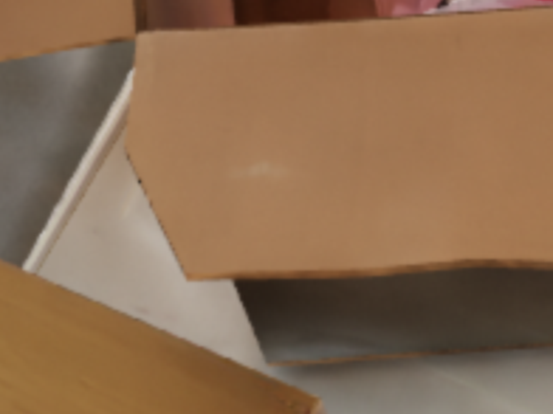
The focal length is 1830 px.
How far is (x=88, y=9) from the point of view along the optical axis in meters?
0.597

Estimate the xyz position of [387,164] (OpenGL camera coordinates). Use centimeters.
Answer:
(3.2, 1.2, -53.1)

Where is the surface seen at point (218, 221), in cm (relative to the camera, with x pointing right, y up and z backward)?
(-1.6, -0.4, -52.1)

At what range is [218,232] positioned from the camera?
0.517 meters

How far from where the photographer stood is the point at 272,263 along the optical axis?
1.657ft

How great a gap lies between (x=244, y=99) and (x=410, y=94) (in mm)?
51

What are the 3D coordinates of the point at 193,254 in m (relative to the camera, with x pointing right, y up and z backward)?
(-0.023, -0.013, -0.511)

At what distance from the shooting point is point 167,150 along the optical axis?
1.792 ft

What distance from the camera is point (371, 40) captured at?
0.575m

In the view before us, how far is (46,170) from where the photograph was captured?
1650 millimetres

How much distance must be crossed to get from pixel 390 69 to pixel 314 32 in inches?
1.25

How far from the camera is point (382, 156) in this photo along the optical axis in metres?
0.534

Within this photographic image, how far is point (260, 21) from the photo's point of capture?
96.5cm

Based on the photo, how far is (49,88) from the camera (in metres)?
1.679
